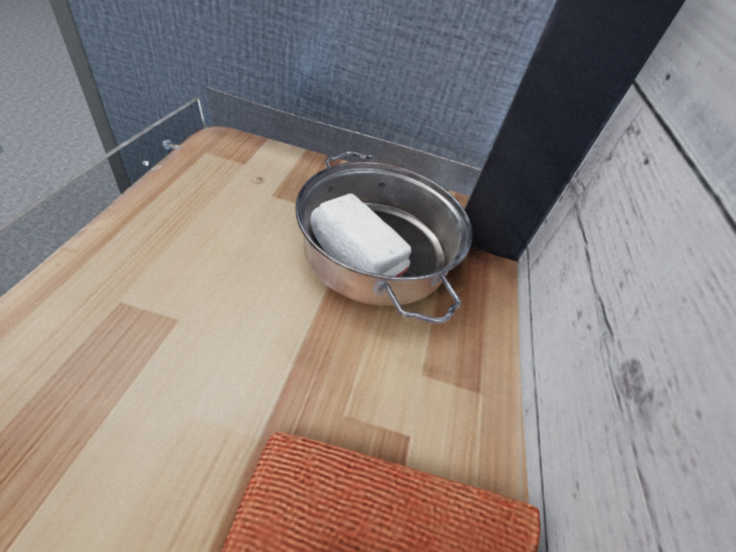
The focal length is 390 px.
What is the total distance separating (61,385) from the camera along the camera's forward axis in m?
0.16

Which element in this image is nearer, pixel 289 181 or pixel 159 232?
pixel 159 232

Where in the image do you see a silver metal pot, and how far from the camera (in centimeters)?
(431, 260), 24.3 centimeters

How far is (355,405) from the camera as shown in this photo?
0.17 meters

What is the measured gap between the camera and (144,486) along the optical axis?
14.2 centimetres

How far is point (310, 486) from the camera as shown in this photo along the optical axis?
0.14 metres

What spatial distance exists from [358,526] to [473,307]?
0.426ft

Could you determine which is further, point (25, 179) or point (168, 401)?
point (25, 179)

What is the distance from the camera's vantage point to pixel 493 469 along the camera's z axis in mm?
166

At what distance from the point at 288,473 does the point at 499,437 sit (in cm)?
9.4

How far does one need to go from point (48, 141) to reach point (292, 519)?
4.979 feet

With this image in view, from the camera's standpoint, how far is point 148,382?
167 mm

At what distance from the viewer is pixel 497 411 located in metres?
0.18

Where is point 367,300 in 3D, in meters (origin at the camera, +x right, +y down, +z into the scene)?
(0.000, 0.013, 0.207)

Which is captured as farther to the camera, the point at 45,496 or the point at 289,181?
the point at 289,181

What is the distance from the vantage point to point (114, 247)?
0.696ft

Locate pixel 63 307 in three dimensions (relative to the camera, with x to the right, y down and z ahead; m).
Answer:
(-0.142, 0.015, 0.184)

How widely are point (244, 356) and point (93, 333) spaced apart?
6.8 cm
